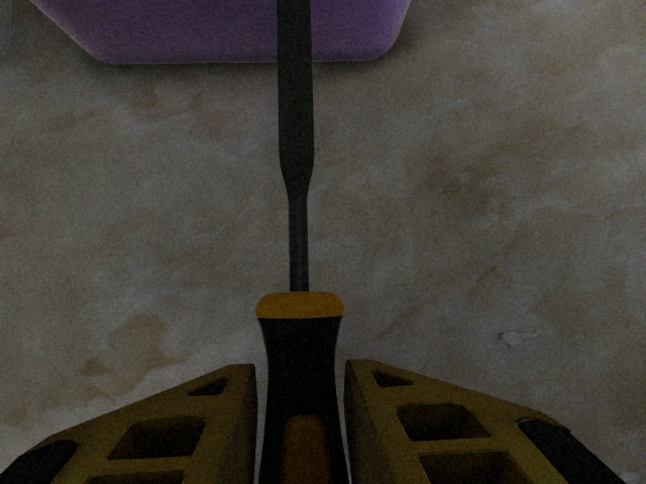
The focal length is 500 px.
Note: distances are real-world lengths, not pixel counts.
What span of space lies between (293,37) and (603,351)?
0.602 ft

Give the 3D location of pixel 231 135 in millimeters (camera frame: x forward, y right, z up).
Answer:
(217, -40, 46)

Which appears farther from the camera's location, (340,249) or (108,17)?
(340,249)

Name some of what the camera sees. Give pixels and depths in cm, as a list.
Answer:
- yellow black flat file (298, 340): 9.1 cm

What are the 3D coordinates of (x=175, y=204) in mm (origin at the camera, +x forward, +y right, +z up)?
(214, -64, 16)

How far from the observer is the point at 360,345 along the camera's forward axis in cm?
20.9

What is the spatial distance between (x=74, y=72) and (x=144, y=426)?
0.198 metres

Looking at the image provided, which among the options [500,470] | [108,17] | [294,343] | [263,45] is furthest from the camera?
[263,45]

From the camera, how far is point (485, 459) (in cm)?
6.2

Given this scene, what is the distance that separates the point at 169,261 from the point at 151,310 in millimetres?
21

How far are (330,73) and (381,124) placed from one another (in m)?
0.032

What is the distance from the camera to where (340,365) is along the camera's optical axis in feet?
0.682

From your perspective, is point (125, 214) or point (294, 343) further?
point (125, 214)

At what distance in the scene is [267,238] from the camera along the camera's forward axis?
0.698 feet

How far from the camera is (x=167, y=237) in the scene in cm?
21.3

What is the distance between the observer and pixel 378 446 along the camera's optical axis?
0.064 meters

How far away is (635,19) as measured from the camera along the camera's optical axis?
22.1cm

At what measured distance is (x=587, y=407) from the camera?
8.12 inches
